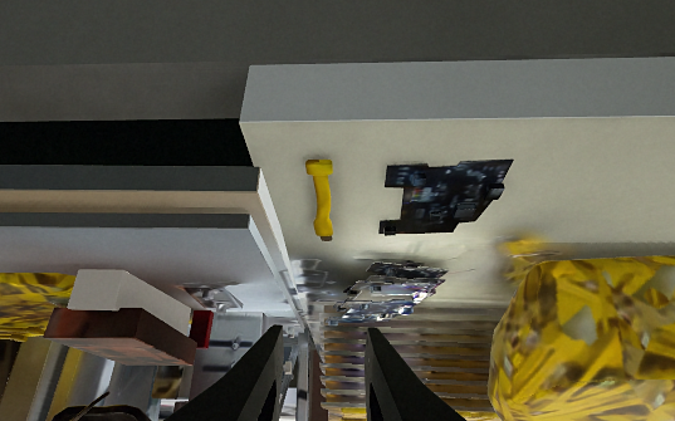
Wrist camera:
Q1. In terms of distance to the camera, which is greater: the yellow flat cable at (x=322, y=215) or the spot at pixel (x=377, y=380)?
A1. yellow flat cable at (x=322, y=215)

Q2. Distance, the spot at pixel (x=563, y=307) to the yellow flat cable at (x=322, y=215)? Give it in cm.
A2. 14.7

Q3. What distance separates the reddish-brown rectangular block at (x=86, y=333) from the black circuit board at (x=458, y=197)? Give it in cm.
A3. 19.8

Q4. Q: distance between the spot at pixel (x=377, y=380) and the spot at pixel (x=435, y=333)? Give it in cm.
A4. 24.1

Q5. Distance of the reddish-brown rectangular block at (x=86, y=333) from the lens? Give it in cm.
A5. 19.1

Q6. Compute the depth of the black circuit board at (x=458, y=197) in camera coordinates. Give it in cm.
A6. 17.4

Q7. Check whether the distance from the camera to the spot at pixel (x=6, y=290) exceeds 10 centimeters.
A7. yes

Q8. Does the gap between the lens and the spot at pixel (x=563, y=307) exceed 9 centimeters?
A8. yes

